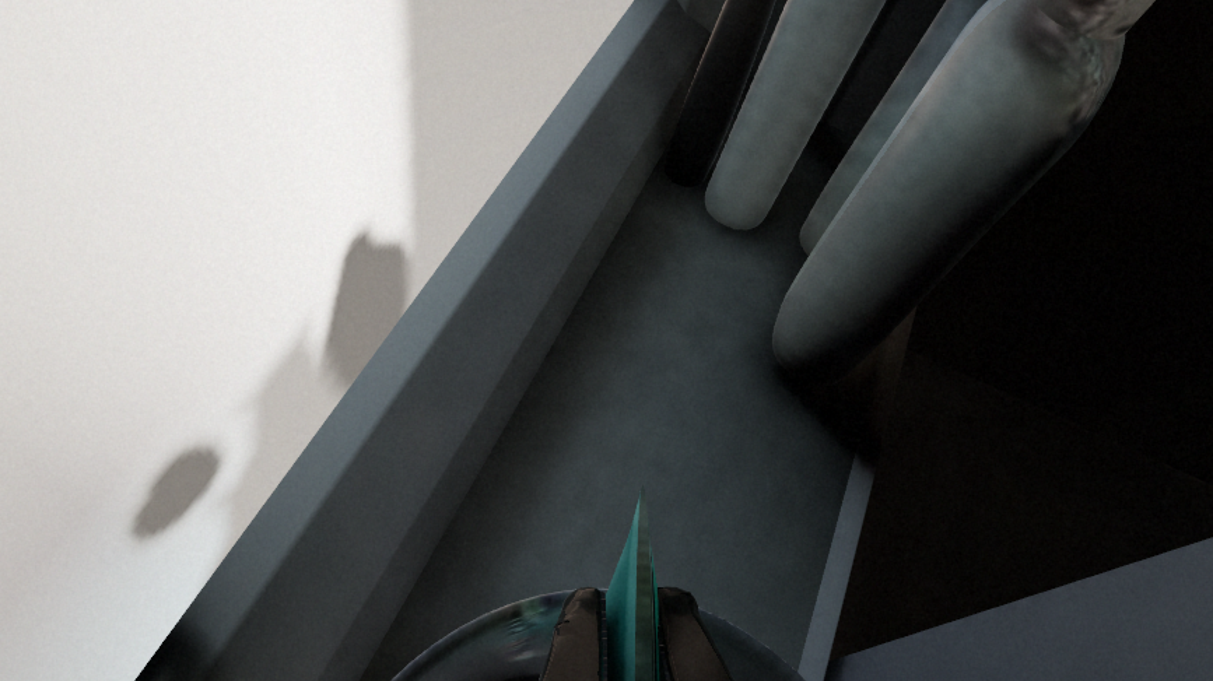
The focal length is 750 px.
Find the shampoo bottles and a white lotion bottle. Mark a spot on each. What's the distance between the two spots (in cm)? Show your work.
Shampoo bottles: at (1016, 104), depth ~ 21.5 cm
White lotion bottle: at (837, 18), depth ~ 28.5 cm
Difference in the image plane ~ 6.2 cm
Depth difference = 28.5 - 21.5 = 7.0 cm
Straight-line distance = sqrt(difference in the image plane**2 + depth difference**2) = sqrt(6.2**2 + 7.0**2) = 9.4 cm
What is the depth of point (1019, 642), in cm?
19.9
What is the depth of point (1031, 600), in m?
0.20
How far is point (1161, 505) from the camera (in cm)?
90.3
